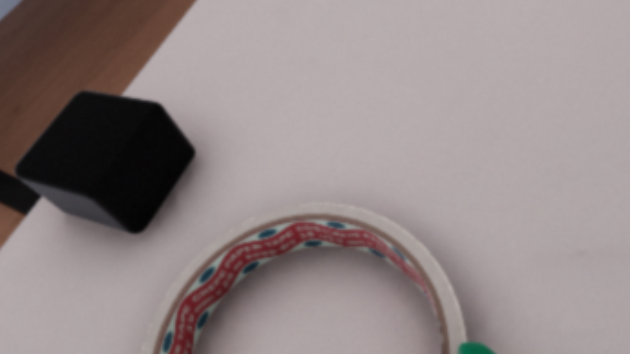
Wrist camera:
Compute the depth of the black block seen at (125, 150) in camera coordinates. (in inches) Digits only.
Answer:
7.4
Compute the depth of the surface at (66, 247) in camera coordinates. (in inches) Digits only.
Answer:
8.4
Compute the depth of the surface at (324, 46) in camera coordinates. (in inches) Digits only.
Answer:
9.3
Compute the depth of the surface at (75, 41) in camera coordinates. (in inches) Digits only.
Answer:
68.3
